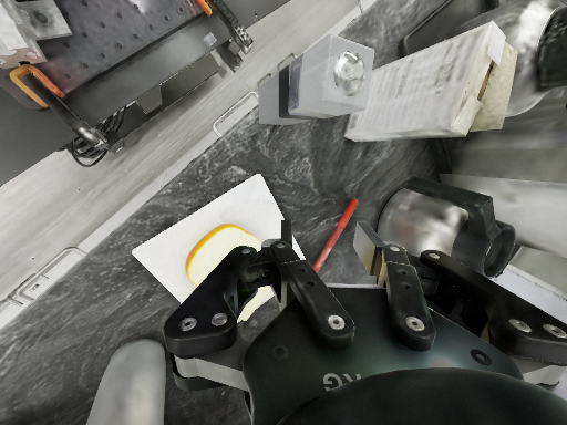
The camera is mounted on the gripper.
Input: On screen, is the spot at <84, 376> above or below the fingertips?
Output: Below.
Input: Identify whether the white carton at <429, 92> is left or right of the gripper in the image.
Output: Right.
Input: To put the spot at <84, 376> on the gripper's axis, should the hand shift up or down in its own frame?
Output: Down.
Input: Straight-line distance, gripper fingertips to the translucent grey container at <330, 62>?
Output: 123 millimeters.
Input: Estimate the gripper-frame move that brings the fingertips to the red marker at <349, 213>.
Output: Right: 85 millimeters, down: 68 millimeters and forward: 209 millimeters.
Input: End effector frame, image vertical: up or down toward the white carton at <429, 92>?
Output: Up.
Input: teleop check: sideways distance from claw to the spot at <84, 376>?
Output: Left: 288 millimeters.
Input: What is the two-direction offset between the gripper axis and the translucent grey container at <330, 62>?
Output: Right: 4 millimeters and up: 118 millimeters.
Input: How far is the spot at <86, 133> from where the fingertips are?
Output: 322 millimeters.
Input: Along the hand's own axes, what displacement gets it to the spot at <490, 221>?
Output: Right: 254 millimeters, down: 48 millimeters and forward: 126 millimeters.
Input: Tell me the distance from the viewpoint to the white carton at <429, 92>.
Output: 243 millimeters.
